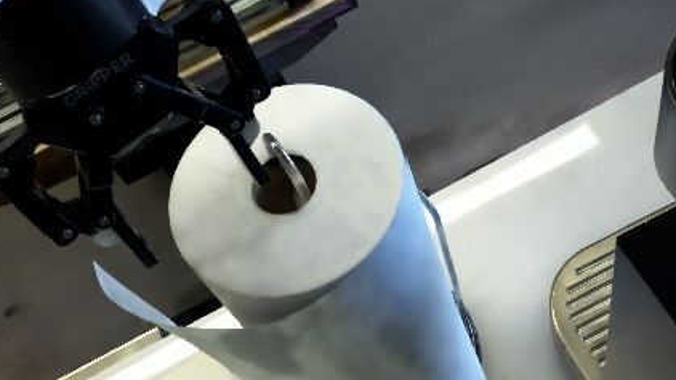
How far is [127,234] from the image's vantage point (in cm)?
46.9

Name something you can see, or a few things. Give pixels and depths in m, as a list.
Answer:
- white paper towel roll [353,358]: 0.560 m

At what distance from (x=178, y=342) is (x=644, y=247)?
1.689 feet

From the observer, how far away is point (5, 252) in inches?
80.46

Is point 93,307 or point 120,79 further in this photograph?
point 93,307

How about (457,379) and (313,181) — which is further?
(457,379)

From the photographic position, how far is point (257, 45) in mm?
1155

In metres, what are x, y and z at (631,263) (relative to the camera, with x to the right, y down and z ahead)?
(0.145, 0.037, 0.462)

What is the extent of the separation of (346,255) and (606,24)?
1.627 m

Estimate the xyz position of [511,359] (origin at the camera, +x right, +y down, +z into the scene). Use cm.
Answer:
(14.8, 14.5, 78.5)

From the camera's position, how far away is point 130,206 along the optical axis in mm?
2029

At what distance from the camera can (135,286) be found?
6.309 ft

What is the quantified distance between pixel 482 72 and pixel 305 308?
1559mm

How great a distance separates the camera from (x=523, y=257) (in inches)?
32.63

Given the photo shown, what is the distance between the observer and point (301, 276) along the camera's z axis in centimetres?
50.2

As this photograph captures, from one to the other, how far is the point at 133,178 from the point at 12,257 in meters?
0.372

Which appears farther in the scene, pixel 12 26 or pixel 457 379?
pixel 457 379

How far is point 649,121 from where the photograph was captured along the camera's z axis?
868mm
